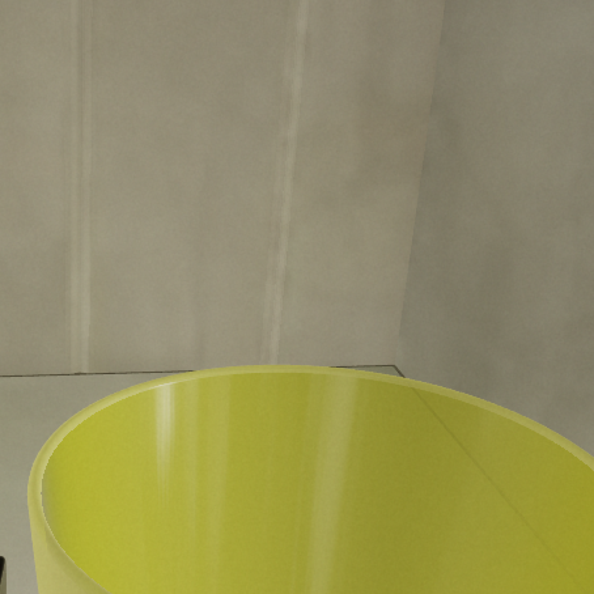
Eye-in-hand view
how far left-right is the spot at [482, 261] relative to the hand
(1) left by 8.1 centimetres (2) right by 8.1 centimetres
2
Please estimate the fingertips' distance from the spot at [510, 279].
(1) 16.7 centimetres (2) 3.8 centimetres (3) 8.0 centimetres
1
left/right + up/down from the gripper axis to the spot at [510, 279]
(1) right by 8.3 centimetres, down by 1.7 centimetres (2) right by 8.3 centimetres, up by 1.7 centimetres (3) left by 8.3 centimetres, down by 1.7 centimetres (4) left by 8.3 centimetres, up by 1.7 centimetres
2
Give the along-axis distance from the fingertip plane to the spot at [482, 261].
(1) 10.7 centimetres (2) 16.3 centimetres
2
